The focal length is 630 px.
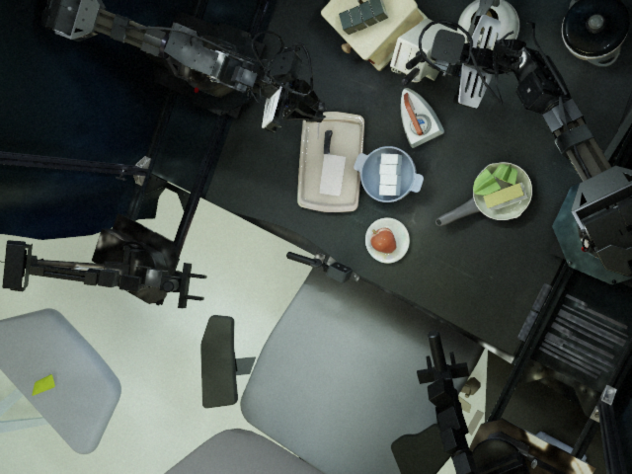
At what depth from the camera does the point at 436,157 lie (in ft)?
4.457

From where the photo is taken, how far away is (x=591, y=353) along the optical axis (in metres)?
1.259

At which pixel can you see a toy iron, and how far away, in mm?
(420, 113), 1343 mm

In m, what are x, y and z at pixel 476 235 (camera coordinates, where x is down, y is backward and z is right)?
(-0.003, -1.333, 0.339)

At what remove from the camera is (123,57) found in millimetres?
1465

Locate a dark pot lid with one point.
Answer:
(592, 34)

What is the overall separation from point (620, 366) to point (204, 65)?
0.971 meters

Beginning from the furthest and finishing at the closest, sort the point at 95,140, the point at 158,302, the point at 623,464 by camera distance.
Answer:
the point at 158,302 > the point at 95,140 > the point at 623,464

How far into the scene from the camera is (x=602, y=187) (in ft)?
2.728

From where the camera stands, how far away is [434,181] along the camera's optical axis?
136.2cm

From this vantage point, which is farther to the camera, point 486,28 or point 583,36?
point 583,36

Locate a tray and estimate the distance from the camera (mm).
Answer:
(348,146), 1430 mm

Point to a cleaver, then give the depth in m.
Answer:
[336,171], 1.438 m

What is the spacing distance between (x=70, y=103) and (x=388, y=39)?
0.683 meters

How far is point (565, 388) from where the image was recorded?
127.9 centimetres

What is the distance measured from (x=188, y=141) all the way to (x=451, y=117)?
2.167ft

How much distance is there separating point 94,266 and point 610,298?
3.679 feet

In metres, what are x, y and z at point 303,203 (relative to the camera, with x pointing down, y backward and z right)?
(-0.077, -1.465, -0.029)

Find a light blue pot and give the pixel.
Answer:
(370, 160)

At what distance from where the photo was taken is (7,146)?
125.0 cm

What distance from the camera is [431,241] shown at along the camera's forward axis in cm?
137.0

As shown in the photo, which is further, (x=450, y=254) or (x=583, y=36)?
(x=450, y=254)
